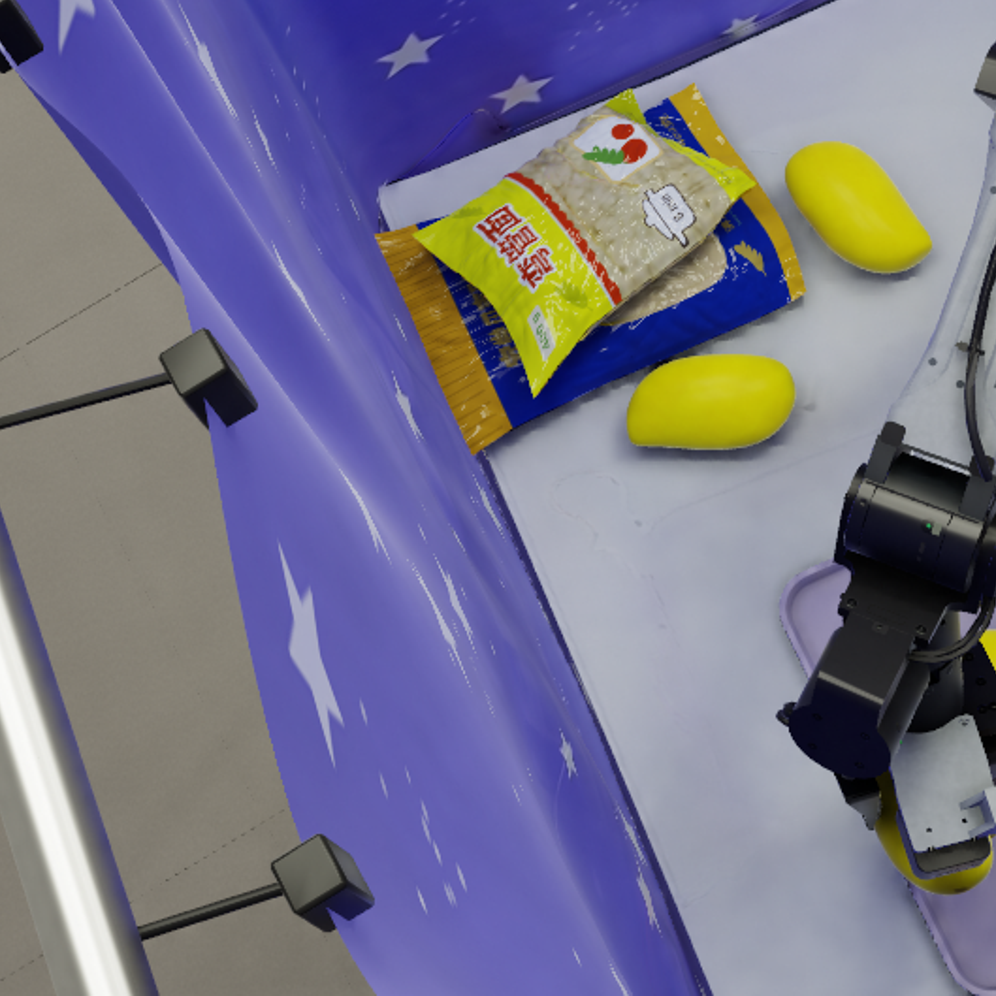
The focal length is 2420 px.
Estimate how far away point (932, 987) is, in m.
1.49
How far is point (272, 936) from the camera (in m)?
2.34
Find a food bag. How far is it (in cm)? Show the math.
Position in the image: (603, 204)
Endpoints: (491, 302), (693, 150)
Span in the image = √((693 - 491)² + (302 - 150)²) = 253 px
Physical span ≈ 17.6 cm
Distance = focal length × physical span / span in the image = 2420 × 17.6 / 253 = 168.3 cm
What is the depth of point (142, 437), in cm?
255.5
